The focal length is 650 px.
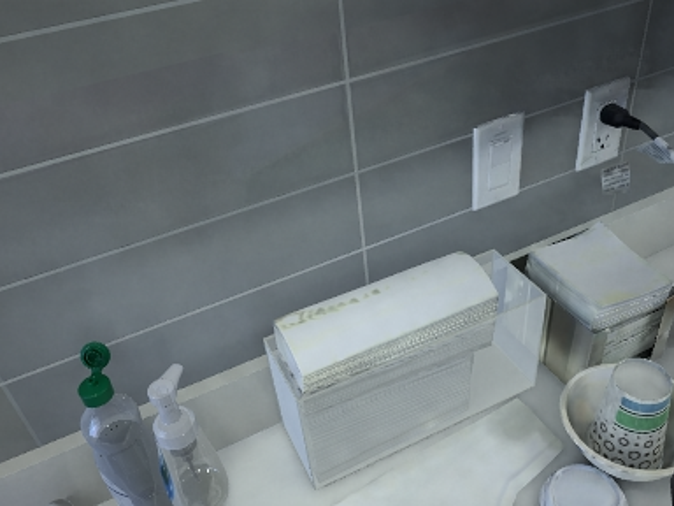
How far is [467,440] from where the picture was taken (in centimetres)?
77.0

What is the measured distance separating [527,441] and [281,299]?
0.334m

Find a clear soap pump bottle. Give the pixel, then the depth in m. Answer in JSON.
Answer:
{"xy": [181, 447], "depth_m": 0.669}

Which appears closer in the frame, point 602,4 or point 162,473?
point 162,473

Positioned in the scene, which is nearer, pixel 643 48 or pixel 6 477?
pixel 6 477

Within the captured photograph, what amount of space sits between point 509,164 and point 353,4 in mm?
294

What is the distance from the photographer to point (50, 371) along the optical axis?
0.661 metres

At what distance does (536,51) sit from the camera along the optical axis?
0.717 meters

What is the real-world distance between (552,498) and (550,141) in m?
0.419

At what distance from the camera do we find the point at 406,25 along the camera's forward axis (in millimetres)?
630

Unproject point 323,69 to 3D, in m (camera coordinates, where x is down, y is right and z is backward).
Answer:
(-0.174, -0.012, -0.617)

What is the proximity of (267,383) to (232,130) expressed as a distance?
0.318 metres

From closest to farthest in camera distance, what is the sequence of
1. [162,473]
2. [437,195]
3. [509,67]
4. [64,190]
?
[64,190]
[162,473]
[509,67]
[437,195]

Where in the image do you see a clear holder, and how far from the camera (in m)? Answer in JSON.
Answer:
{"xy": [432, 380], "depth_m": 0.726}

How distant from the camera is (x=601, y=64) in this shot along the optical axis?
0.770 m

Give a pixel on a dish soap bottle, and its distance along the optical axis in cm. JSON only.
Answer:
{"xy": [121, 455], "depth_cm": 62.8}

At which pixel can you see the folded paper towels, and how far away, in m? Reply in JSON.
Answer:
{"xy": [443, 285], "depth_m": 0.704}

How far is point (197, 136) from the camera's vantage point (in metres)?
0.598

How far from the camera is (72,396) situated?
2.259ft

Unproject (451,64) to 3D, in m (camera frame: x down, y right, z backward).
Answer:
(-0.198, 0.121, -0.677)

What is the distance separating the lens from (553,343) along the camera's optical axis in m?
0.815
